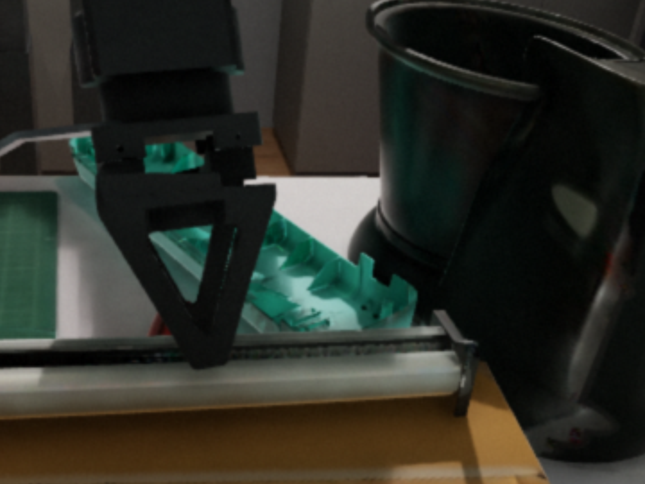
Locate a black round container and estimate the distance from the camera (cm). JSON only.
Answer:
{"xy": [439, 155], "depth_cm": 52.8}

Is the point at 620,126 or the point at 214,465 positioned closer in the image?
the point at 214,465

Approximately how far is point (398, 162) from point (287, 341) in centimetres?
20.5

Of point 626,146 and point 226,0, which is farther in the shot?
point 626,146

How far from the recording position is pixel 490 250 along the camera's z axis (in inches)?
20.38

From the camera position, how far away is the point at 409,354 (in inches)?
15.63

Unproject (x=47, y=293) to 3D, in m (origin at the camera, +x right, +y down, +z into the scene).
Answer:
(-0.183, 0.035, 0.569)

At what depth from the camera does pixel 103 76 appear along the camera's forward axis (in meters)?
0.33

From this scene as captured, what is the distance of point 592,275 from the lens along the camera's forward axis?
447 mm

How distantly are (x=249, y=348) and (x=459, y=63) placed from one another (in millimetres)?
350

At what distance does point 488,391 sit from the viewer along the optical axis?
42.4 cm

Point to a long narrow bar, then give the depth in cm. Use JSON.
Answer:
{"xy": [81, 373], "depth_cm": 36.2}

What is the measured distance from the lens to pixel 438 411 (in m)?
0.41

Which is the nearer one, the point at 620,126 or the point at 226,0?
the point at 226,0

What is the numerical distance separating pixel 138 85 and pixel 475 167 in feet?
0.81

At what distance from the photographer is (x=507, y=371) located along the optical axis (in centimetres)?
49.8

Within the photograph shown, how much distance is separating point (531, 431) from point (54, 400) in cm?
26.9

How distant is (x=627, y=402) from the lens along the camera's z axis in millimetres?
475

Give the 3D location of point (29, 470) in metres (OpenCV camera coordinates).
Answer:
(-0.120, 0.095, 0.351)
